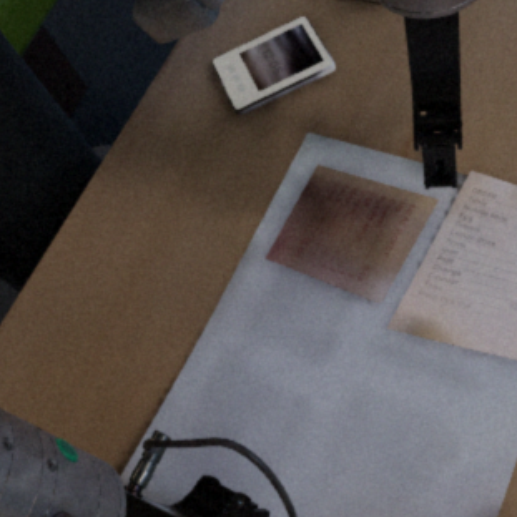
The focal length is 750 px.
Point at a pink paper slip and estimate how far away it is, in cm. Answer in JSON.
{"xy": [334, 240], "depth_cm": 51.8}
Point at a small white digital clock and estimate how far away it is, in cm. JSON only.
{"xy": [293, 54], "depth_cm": 60.7}
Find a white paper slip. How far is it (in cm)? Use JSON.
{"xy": [469, 275], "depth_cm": 48.0}
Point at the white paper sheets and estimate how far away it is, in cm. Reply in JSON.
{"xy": [333, 411], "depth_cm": 46.4}
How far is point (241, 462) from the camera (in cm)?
46.3
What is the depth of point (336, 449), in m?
0.452
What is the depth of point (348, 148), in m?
0.555
